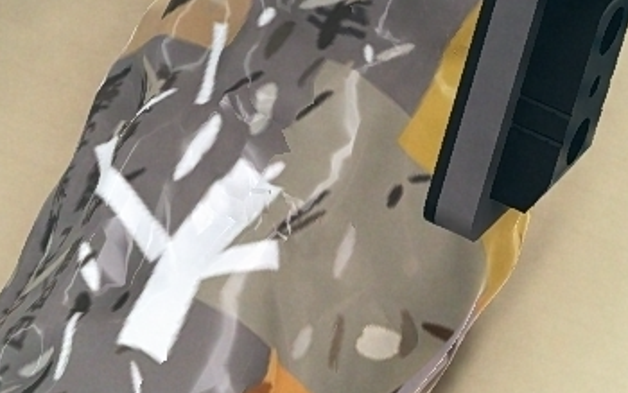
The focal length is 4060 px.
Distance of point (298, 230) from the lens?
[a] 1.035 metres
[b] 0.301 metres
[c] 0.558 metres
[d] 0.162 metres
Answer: [c] 0.558 metres
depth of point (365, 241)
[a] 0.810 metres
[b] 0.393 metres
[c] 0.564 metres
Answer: [c] 0.564 metres
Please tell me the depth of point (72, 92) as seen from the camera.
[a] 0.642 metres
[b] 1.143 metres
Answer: [a] 0.642 metres
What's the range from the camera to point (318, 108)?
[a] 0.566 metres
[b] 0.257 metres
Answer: [a] 0.566 metres
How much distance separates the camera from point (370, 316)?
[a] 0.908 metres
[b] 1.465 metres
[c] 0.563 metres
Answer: [c] 0.563 metres
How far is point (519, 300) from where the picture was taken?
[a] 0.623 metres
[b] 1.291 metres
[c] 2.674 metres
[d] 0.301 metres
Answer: [a] 0.623 metres
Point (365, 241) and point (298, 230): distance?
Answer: 0.011 metres
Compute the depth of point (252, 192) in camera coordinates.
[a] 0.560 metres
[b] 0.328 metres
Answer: [a] 0.560 metres
